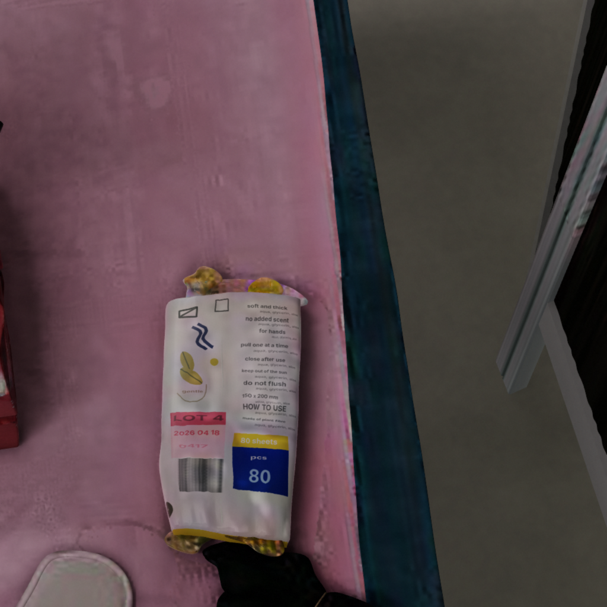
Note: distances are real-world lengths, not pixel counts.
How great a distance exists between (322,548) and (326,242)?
0.25 meters

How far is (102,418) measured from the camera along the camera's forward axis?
1788mm

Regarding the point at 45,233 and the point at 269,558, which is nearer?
the point at 269,558

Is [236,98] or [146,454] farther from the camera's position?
[236,98]

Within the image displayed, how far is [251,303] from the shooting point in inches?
70.38

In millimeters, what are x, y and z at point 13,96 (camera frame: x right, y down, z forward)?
(-233, -166, 1887)

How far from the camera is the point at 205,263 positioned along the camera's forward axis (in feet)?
6.04

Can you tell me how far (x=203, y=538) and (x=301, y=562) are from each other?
7.5 cm

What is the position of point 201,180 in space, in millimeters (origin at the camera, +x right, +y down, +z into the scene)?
(-81, -98, 1868)

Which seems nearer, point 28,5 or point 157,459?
point 157,459

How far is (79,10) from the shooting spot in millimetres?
1920

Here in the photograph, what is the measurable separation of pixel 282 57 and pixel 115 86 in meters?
0.14

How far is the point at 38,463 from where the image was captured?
1773 mm

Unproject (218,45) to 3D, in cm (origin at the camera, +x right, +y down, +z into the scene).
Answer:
(-6.9, -21.0, 191.4)

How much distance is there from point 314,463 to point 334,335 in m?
0.11

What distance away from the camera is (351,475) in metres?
1.78

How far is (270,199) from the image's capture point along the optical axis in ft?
6.12

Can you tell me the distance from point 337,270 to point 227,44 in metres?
0.22

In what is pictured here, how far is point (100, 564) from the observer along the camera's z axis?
1.74 m

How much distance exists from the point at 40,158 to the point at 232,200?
0.16m

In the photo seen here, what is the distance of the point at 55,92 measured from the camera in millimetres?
1891
